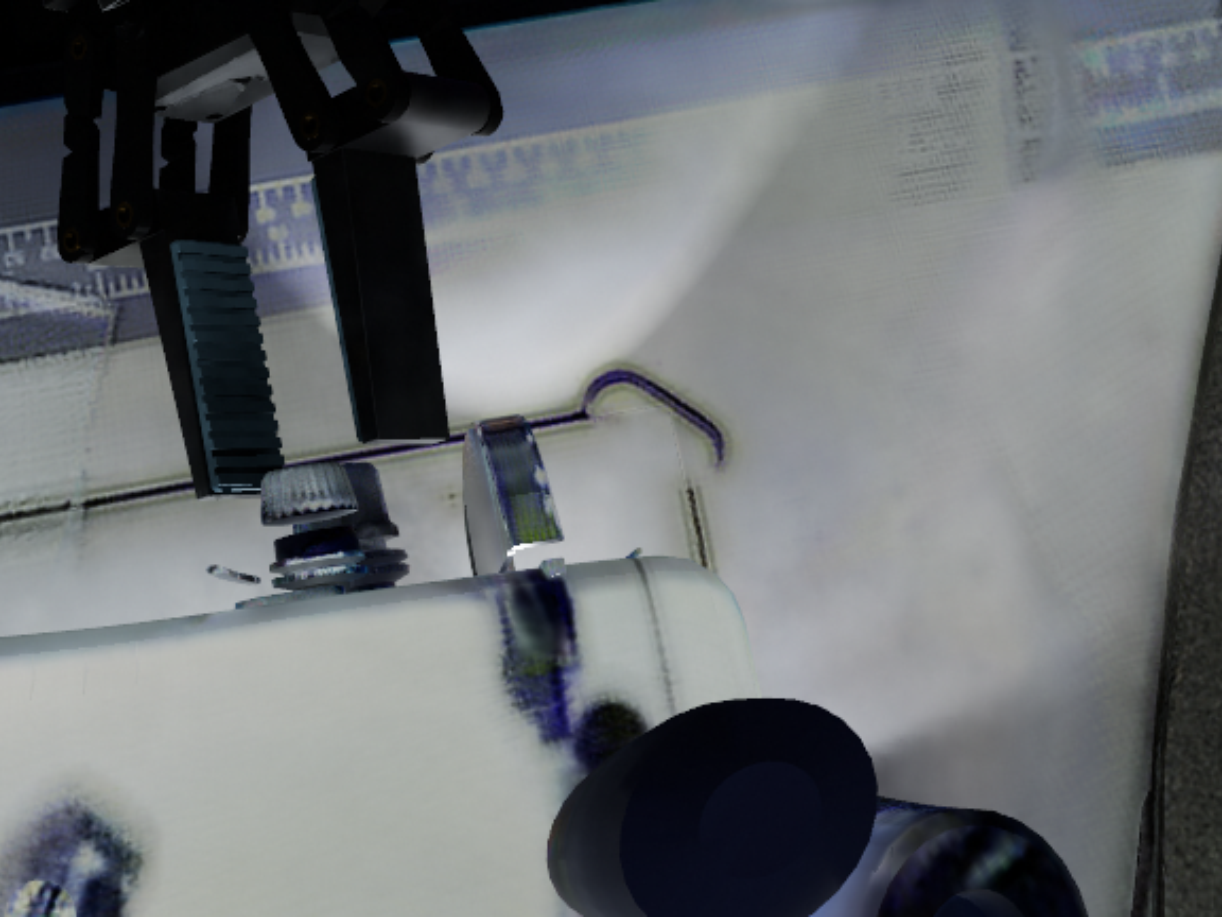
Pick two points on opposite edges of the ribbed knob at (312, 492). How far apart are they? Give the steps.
True span ≈ 1.7 cm
Edges: (261, 501), (352, 486)
Span in the image = √((352 − 261)² + (501 − 486)²) = 92 px
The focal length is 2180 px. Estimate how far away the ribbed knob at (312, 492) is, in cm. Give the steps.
Distance = focal length × true span ÷ span in the image = 2180 × 1.7 ÷ 92 = 40.3 cm
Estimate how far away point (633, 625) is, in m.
0.378
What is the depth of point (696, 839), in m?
0.239
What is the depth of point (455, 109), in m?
0.464
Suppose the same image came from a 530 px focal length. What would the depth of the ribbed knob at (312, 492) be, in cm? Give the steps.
Distance = focal length × true span ÷ span in the image = 530 × 1.7 ÷ 92 = 9.8 cm
